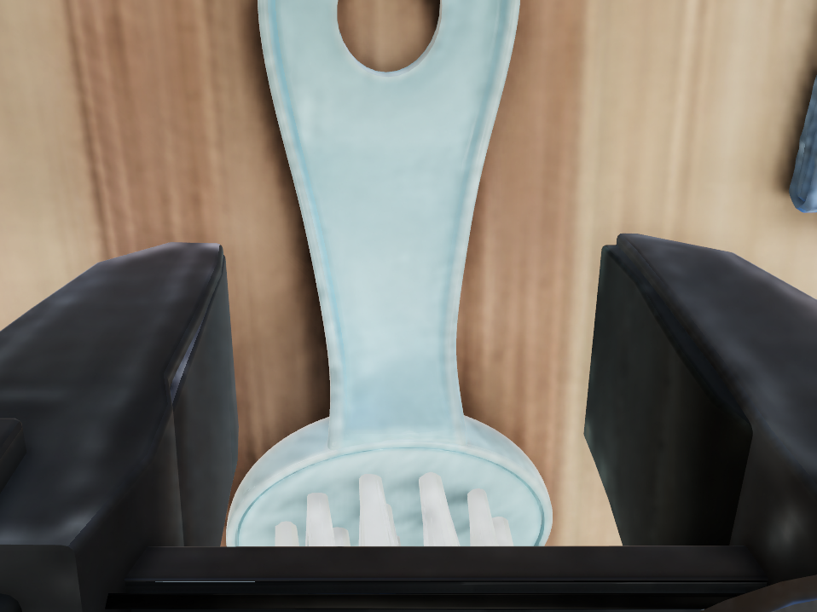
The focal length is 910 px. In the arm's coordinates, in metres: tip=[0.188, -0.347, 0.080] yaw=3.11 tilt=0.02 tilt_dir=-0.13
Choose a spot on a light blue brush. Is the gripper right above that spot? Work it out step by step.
Light blue brush: pixel (390, 308)
Where the gripper would land: (406, 271)
Gap right in the picture ≈ -0.002 m
Gap up in the picture ≈ -0.004 m
Picture right, in the arm's axes = (cos(yaw), sin(yaw)) = (cos(3.11), sin(3.11)) = (-1.000, 0.032)
Picture up, in the arm's axes = (-sin(yaw), cos(yaw)) = (-0.032, -1.000)
Move = gap right × picture right + gap up × picture up = -0.002 × (-1.000, 0.032) + (-0.004) × (-0.032, -1.000) = (0.002, 0.004) m
Target = tip + move = (0.188, -0.347) + (0.002, 0.004) = (0.190, -0.343) m
Distance to move = √(0.002² + 0.004²) = 0.004 m
Lined up (within 0.02 m)? 0.004 < 0.02, so yes
